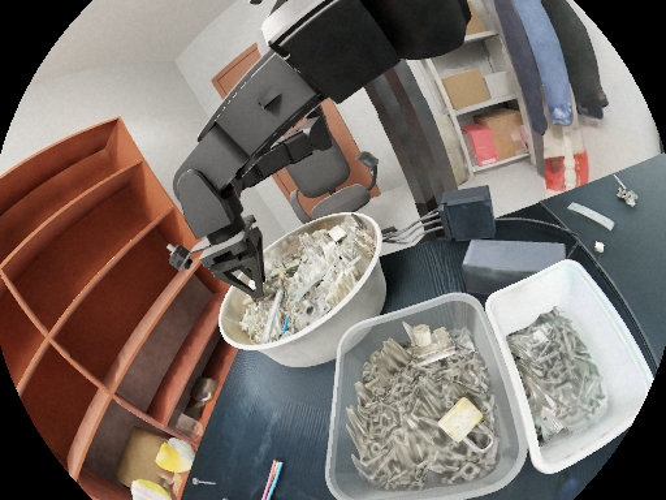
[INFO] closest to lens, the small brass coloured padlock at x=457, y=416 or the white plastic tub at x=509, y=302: the small brass coloured padlock
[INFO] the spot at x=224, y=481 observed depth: 18.9cm
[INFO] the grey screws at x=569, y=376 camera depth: 11.3cm
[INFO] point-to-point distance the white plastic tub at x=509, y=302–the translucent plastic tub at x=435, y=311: 8.1cm
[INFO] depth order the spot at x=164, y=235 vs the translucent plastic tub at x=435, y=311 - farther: the spot at x=164, y=235
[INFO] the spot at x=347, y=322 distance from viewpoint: 26.1cm
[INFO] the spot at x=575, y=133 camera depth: 77.8cm
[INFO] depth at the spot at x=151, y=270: 134.8cm
